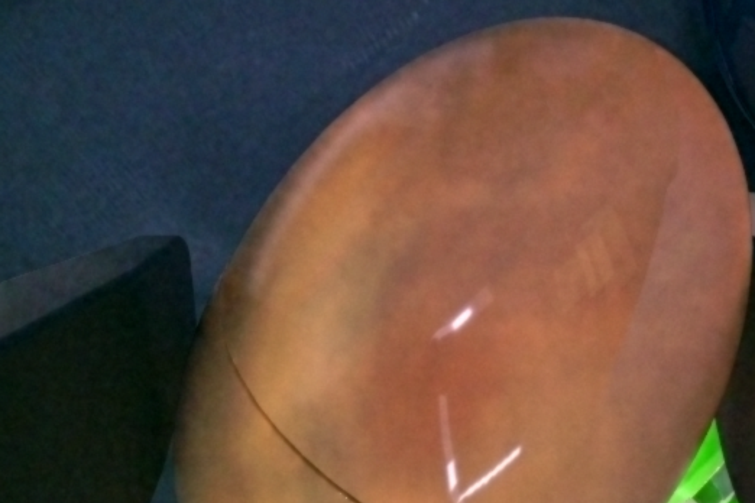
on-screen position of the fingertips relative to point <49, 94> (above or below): below
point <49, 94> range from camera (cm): 18.3
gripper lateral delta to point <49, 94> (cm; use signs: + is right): -6.6
